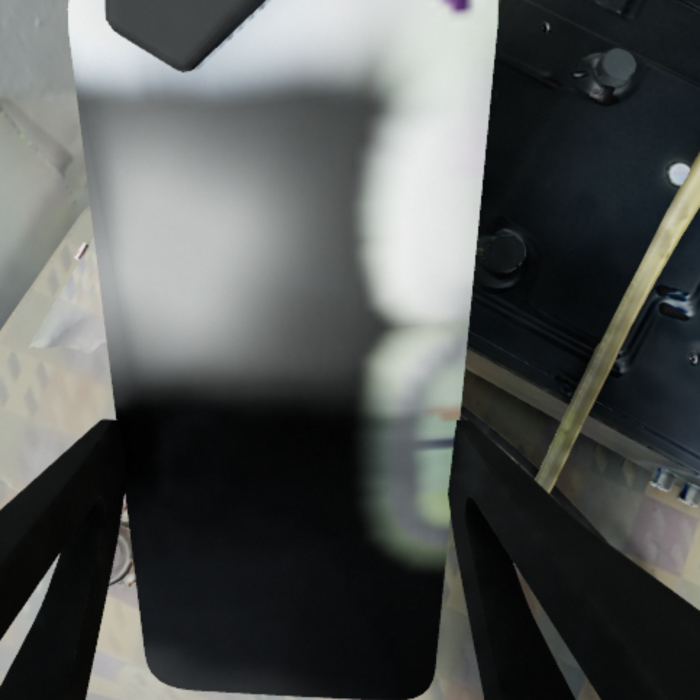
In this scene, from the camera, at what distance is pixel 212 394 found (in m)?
0.103

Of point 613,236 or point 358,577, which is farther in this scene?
point 613,236

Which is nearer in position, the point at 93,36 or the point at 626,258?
the point at 93,36

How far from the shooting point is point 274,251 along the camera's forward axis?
0.095m

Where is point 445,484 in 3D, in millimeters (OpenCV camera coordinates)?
(19, 29, 113)

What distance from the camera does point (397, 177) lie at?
92 millimetres

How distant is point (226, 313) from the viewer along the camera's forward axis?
0.098 m

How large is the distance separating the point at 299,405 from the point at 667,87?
0.776ft

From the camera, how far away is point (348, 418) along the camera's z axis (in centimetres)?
10.7

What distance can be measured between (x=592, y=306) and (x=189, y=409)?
0.183 metres

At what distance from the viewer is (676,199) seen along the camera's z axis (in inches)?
9.30

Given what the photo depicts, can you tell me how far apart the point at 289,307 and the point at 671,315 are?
19.8cm

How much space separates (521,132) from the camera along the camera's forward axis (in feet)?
0.783

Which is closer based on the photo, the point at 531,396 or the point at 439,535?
the point at 439,535

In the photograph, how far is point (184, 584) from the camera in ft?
0.385

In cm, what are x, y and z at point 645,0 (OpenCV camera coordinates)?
(13.0, -15.6, 25.2)

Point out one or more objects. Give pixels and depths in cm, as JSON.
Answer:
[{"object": "phone", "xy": [303, 326], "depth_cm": 10.0}]
